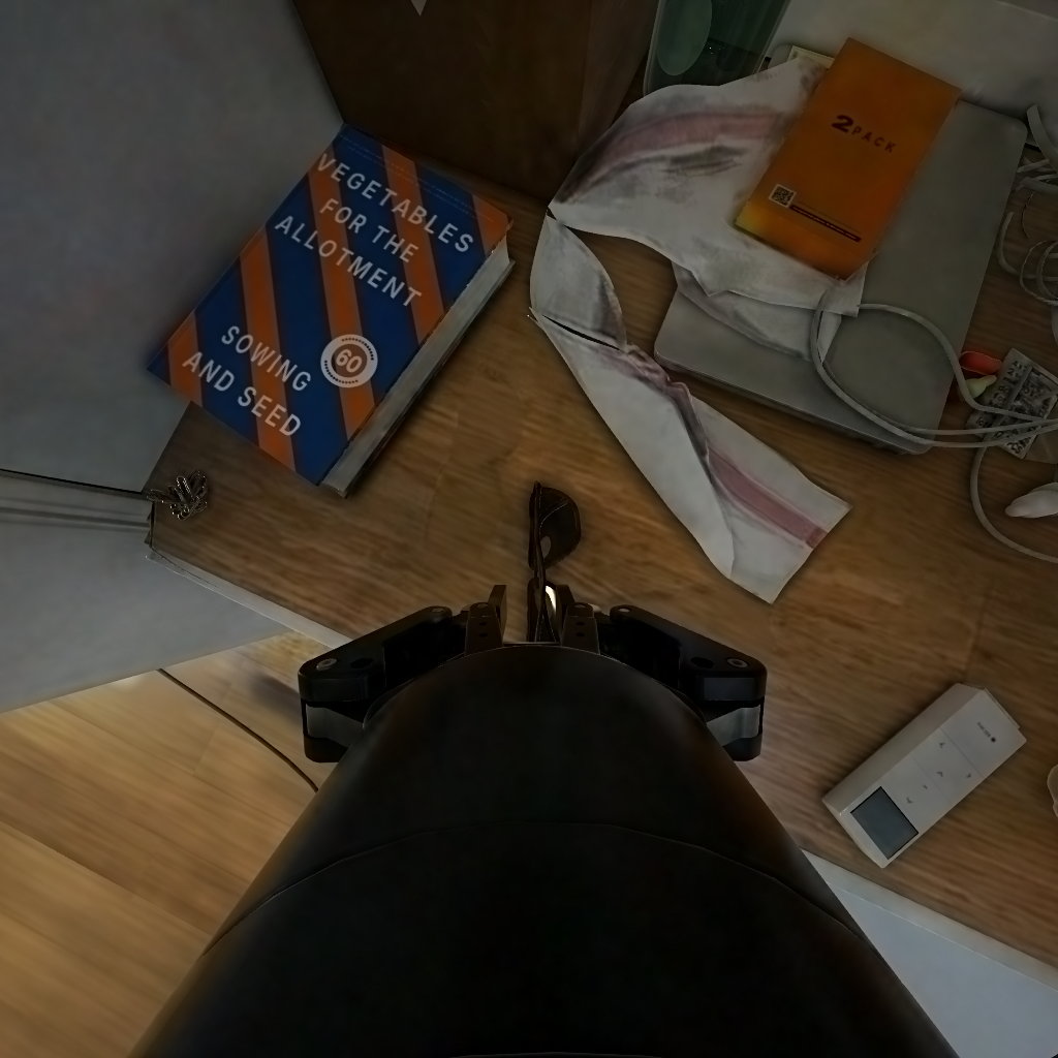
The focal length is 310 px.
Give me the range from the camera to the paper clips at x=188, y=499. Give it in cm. around 24.2 centimeters
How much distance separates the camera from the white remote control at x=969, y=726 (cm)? around 20.8 centimeters
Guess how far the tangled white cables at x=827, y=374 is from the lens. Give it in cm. around 22.5 centimeters
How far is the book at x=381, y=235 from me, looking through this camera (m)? around 0.225 meters
